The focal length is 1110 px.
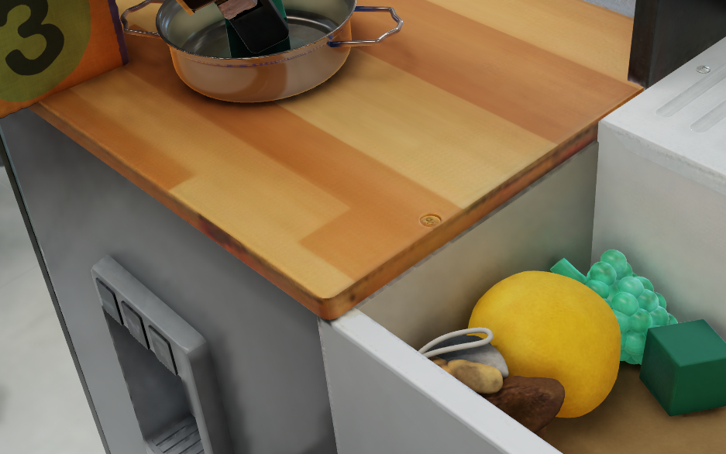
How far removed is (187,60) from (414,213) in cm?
14.5

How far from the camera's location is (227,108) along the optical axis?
0.534 metres

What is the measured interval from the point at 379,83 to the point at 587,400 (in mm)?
184

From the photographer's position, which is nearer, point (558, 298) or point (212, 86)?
point (558, 298)

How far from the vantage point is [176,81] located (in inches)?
21.95

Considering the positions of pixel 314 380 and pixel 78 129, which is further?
pixel 78 129

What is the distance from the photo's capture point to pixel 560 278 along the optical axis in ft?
1.569

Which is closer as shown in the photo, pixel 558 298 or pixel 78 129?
pixel 558 298

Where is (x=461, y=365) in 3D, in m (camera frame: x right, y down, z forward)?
(0.040, 0.056, 0.447)

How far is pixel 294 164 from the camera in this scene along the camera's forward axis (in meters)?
0.493

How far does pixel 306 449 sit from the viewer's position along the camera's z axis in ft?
1.747

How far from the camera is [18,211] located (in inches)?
57.41

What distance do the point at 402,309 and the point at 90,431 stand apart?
77.3 cm

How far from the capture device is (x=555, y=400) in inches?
17.03

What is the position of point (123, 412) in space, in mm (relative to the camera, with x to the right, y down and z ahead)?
(-168, 130, 776)

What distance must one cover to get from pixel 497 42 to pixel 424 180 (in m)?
0.119

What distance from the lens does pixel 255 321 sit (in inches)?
19.89

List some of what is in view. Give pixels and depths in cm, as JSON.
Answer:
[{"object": "green block", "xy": [682, 367], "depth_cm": 48.2}]
